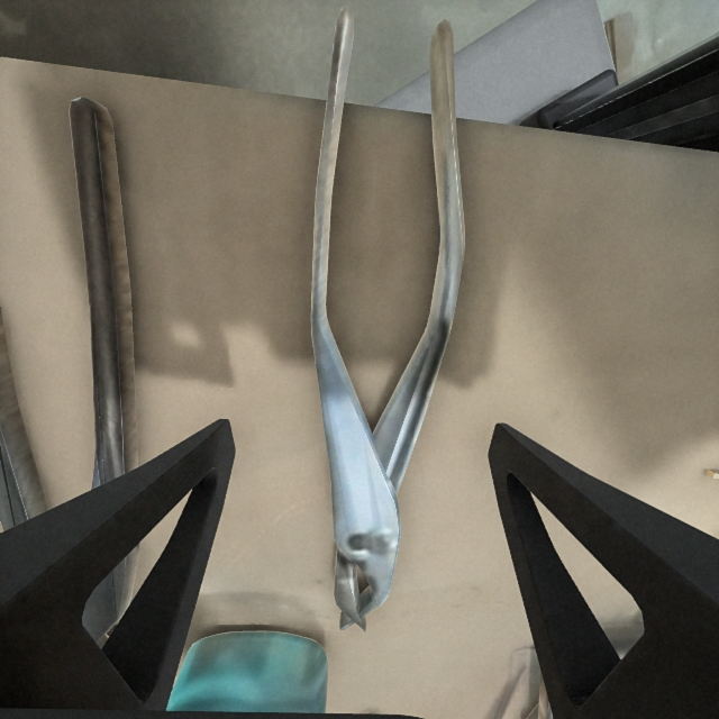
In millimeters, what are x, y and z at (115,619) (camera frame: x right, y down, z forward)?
(-105, 112, 161)

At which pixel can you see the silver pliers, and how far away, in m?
[355, 491], 0.136 m

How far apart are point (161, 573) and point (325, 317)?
7.9cm

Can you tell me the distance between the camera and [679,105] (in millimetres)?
385

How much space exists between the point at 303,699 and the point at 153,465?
0.441 feet

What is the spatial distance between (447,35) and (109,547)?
129 millimetres

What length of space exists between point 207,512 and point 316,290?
6.8 centimetres

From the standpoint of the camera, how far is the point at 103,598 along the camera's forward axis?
154 millimetres

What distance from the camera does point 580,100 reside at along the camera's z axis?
592 mm

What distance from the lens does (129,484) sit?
72mm

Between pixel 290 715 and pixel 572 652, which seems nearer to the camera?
pixel 290 715

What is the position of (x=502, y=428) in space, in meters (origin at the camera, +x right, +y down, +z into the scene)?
(0.041, 0.020, 0.107)

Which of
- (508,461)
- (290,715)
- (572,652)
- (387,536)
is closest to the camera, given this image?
(290,715)

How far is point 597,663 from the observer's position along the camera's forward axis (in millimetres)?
80

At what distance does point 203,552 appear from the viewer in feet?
0.319

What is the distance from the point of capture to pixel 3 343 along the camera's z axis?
0.125m

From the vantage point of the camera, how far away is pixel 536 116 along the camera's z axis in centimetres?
60.8

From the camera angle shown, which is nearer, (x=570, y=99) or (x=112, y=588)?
(x=112, y=588)
